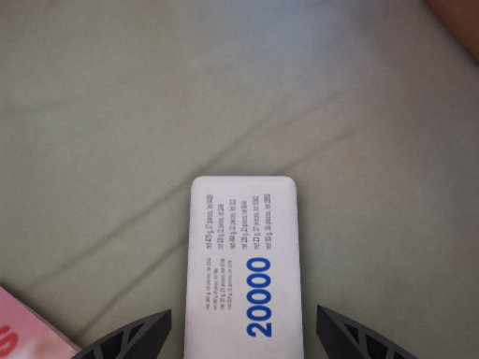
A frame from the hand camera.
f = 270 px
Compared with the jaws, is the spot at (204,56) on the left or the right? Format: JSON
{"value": "left"}
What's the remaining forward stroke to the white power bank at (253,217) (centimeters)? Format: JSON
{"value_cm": 3.0}
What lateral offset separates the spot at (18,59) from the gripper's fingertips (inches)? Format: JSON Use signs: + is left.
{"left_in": 7.1}
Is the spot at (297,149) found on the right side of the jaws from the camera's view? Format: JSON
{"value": true}
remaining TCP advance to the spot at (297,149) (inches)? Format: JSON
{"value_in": 2.9}
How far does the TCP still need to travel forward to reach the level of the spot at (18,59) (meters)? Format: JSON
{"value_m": 0.102}
